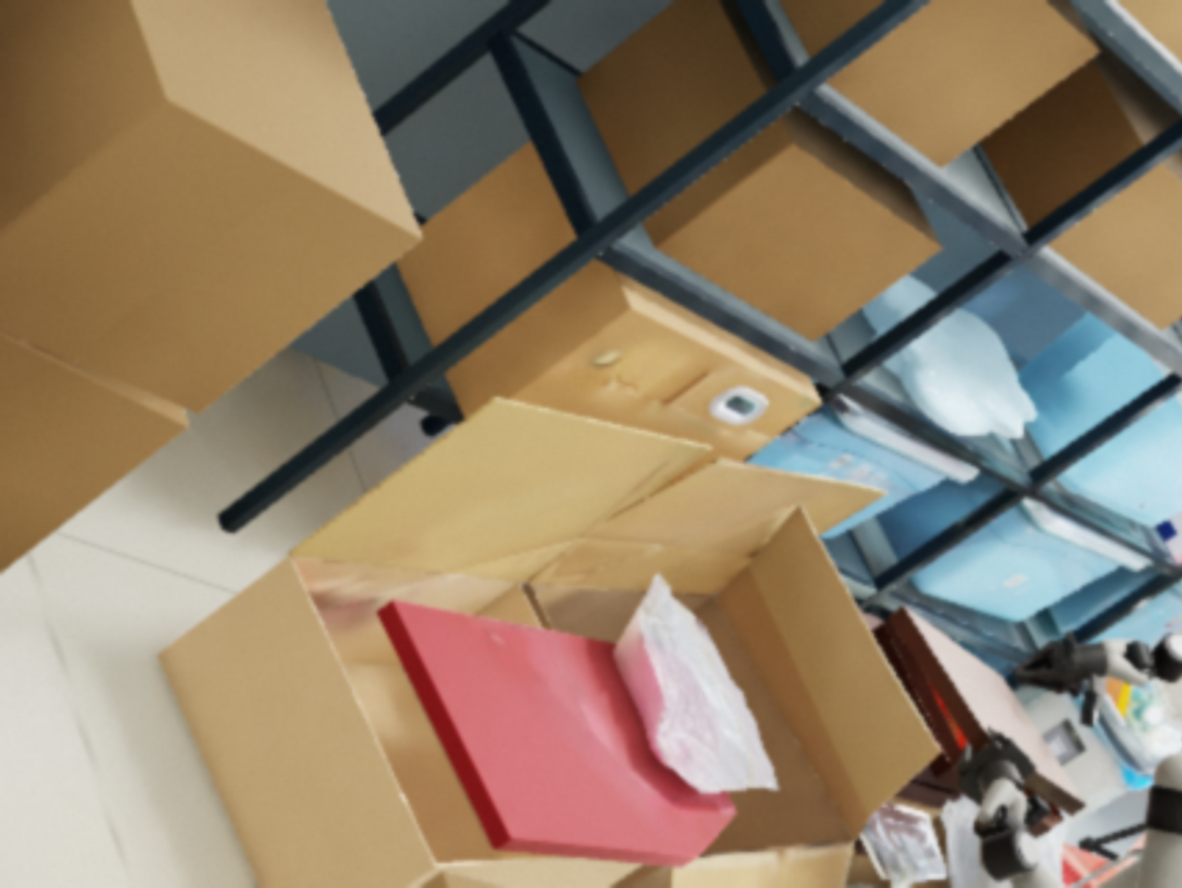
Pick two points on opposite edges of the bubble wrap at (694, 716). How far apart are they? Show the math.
Physical span ≈ 28.0 cm
Edges: (645, 596), (725, 790)
Span in pixels = √((725 − 645)² + (790 − 596)²) = 210 px
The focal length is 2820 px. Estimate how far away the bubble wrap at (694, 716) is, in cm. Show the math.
Depth = focal length × physical span ÷ span in pixels = 2820 × 28.0 ÷ 210 = 376.0 cm
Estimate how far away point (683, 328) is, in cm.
368.5
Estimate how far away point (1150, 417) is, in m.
4.595
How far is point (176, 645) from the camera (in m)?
3.357
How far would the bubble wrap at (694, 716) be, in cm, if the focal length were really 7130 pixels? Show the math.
Depth = focal length × physical span ÷ span in pixels = 7130 × 28.0 ÷ 210 = 950.7 cm
